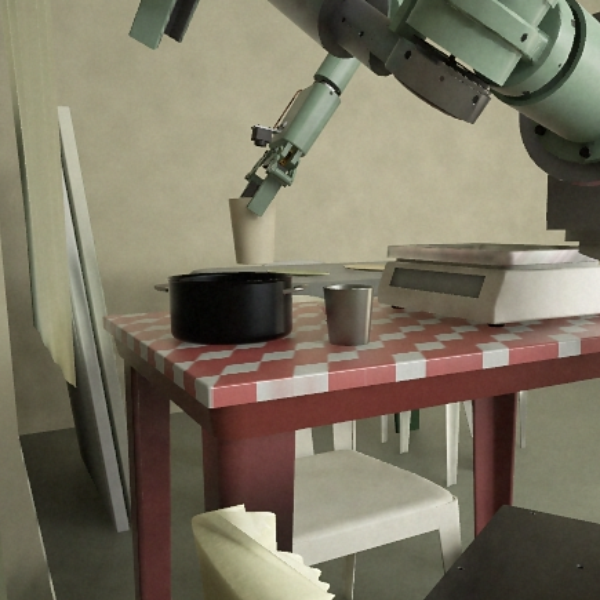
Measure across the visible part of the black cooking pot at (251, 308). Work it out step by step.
Actual span ≈ 16.5 cm
Opposite edges: (169, 308), (292, 308)
Span in the image = 292 - 169 = 123 px
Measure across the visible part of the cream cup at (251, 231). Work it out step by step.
Actual span ≈ 5.8 cm
Opposite edges: (232, 231), (274, 231)
Span in the image = 274 - 232 = 42 px
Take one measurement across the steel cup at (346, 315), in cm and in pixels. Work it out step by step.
Actual span ≈ 6.1 cm
Opposite edges: (325, 315), (372, 315)
Span in the image = 372 - 325 = 47 px
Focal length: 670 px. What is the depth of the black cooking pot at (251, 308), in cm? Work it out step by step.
Distance from the camera = focal length · actual span / span in the image = 670 · 16.5 / 123 = 89.9 cm
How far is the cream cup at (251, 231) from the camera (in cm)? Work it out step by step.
Distance from the camera = focal length · actual span / span in the image = 670 · 5.8 / 42 = 92.5 cm
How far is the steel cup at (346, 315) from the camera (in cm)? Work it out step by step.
Distance from the camera = focal length · actual span / span in the image = 670 · 6.1 / 47 = 87.0 cm
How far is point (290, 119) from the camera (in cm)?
92.5
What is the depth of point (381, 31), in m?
0.541
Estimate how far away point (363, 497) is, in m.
1.232
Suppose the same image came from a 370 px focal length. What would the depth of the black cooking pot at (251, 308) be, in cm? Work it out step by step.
Distance from the camera = focal length · actual span / span in the image = 370 · 16.5 / 123 = 49.6 cm
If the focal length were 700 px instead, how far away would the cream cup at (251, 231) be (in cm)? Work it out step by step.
Distance from the camera = focal length · actual span / span in the image = 700 · 5.8 / 42 = 96.7 cm
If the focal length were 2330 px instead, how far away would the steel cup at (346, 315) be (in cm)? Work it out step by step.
Distance from the camera = focal length · actual span / span in the image = 2330 · 6.1 / 47 = 302.4 cm
